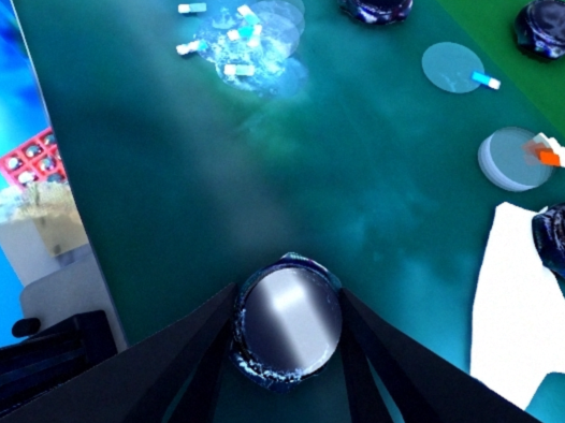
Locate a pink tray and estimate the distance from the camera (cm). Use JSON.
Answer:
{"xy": [47, 154], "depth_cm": 93.7}

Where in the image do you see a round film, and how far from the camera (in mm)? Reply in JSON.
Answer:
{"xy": [290, 70], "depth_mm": 159}

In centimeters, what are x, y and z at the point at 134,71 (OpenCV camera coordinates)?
(-9.6, -9.3, 16.6)

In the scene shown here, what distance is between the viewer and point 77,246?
2.540ft

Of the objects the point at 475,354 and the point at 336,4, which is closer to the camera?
the point at 475,354

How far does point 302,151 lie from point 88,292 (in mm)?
740

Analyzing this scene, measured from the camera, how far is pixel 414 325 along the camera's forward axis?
4.72 inches

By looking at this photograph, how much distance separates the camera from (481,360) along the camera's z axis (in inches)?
4.33

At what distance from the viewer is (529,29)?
0.158 m

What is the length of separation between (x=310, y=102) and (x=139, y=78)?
113 millimetres

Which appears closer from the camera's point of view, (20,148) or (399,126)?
(399,126)

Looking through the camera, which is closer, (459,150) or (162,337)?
(162,337)

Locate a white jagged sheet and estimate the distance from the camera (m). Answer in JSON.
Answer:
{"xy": [516, 350], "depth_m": 0.110}

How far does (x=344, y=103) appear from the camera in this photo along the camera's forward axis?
0.510 ft

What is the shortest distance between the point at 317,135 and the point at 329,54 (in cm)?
6.6

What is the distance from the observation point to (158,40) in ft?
0.565

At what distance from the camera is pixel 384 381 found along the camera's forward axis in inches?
2.37

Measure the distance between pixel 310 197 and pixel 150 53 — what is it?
0.148m

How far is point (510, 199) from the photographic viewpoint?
13.5 centimetres

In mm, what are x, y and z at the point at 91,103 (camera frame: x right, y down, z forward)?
(-118, -68, 160)

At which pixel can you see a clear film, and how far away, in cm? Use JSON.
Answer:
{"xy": [468, 68], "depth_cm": 15.8}
